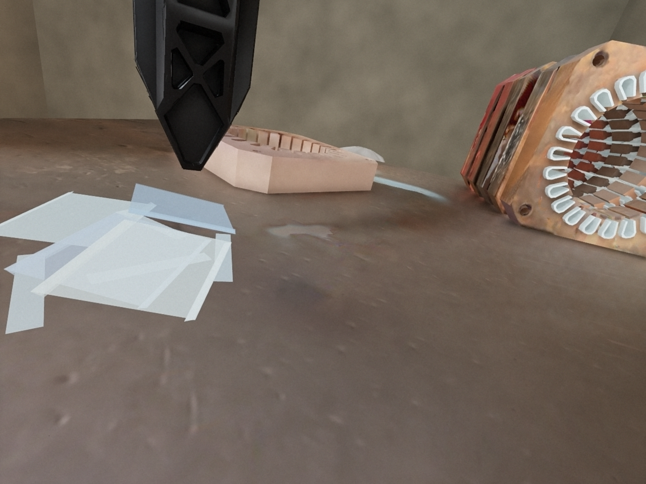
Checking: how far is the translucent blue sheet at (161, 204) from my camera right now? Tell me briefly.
118 millimeters from the camera.

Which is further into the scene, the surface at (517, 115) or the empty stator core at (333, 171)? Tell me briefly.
I'd go with the surface at (517, 115).

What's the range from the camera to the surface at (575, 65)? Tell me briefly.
203 millimeters or so.

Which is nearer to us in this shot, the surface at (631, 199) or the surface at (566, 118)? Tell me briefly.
Going with the surface at (566, 118).

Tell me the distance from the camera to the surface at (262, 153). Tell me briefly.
Its depth is about 178 millimeters.

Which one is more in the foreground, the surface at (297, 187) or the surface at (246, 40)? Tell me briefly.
That would be the surface at (246, 40).

